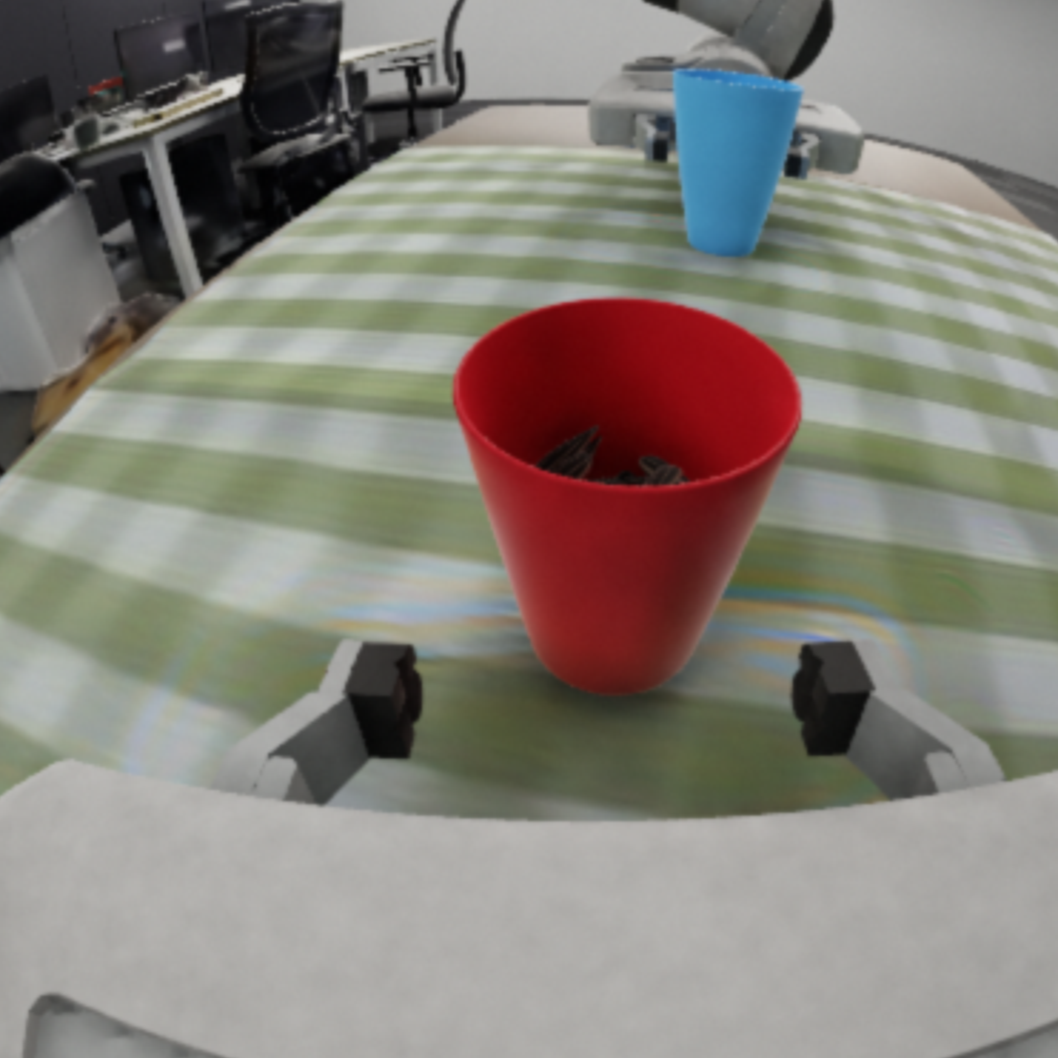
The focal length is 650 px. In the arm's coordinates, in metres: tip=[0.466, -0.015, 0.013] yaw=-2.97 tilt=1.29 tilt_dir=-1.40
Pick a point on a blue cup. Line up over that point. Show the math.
Blue cup: at (740, 132)
Where the gripper would land: (603, 742)
Offset right in the picture ≈ 0.077 m
Offset up in the picture ≈ 0.290 m
Picture right, in the arm's axes = (cos(yaw), sin(yaw)) = (cos(-2.97), sin(-2.97)) = (-0.985, -0.171)
Picture up, in the arm's axes = (-sin(yaw), cos(yaw)) = (0.171, -0.985)
Move = offset right * picture right + offset up * picture up = 0.077 * (-0.985, -0.171) + 0.290 * (0.171, -0.985) = (-0.026, -0.299) m
Target = tip + move = (0.466, -0.015) + (-0.026, -0.299) = (0.440, -0.314) m
Length of the move = sqrt((-0.026)^2 + (-0.299)^2) = 0.300 m
Lined up already (within 0.02 m)? 0.300 >= 0.02, so no
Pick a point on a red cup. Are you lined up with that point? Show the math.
Red cup: at (637, 372)
Where the gripper would land: (603, 742)
Offset right in the picture ≈ 0.008 m
Offset up in the picture ≈ 0.066 m
Picture right, in the arm's axes = (cos(yaw), sin(yaw)) = (cos(-2.97), sin(-2.97)) = (-0.985, -0.171)
Picture up, in the arm's axes = (-sin(yaw), cos(yaw)) = (0.171, -0.985)
Move = offset right * picture right + offset up * picture up = 0.008 * (-0.985, -0.171) + 0.066 * (0.171, -0.985) = (0.003, -0.066) m
Target = tip + move = (0.466, -0.015) + (0.003, -0.066) = (0.469, -0.081) m
Length of the move = sqrt(0.003^2 + (-0.066)^2) = 0.066 m
Lined up (within 0.02 m)? 0.066 >= 0.02, so no
